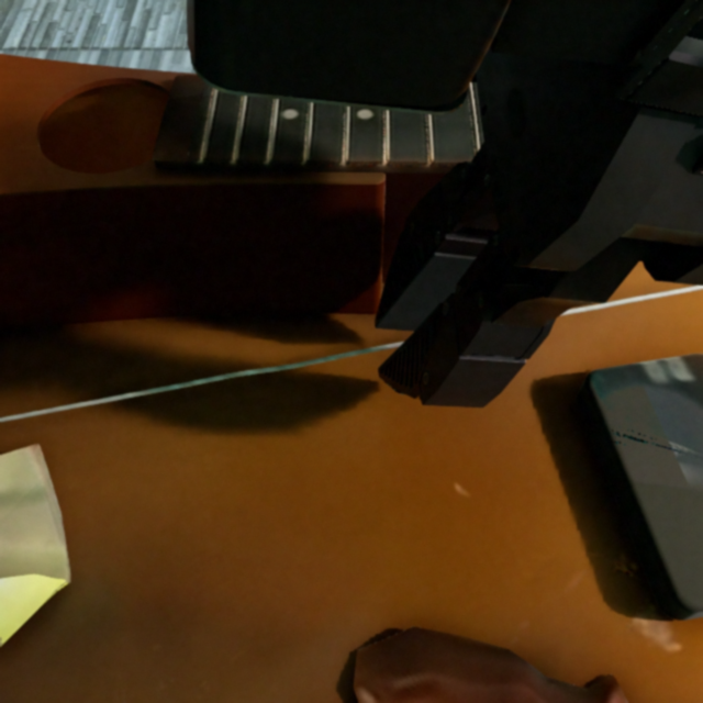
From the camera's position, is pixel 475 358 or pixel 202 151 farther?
pixel 202 151

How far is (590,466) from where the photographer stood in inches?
12.11

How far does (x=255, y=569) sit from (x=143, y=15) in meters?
1.558

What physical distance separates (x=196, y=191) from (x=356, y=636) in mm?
184

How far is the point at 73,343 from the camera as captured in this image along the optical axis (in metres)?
0.346

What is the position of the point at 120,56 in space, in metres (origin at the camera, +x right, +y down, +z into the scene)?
(-0.478, -0.609, 1.468)

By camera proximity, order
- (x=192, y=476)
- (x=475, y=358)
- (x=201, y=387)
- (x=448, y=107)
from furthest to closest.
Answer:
(x=201, y=387) → (x=192, y=476) → (x=475, y=358) → (x=448, y=107)

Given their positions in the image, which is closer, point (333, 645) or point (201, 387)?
point (333, 645)

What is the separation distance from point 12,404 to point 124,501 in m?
0.076

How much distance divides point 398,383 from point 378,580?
0.258 feet

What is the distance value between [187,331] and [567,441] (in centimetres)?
18.6

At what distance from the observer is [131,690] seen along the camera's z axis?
26.2cm

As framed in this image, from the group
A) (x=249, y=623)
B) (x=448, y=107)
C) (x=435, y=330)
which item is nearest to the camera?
(x=448, y=107)

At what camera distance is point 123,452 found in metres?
0.314

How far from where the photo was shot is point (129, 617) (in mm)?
276

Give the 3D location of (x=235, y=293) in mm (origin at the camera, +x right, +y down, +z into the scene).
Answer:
(-55, -27, 338)

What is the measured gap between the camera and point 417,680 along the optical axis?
0.836ft

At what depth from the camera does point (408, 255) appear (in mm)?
283

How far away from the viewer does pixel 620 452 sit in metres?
0.290

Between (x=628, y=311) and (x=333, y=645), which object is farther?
(x=628, y=311)

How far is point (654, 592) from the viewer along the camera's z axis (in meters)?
0.274

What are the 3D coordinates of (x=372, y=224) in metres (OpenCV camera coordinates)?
(0.009, -0.053, 0.297)

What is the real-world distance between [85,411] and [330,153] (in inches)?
6.36
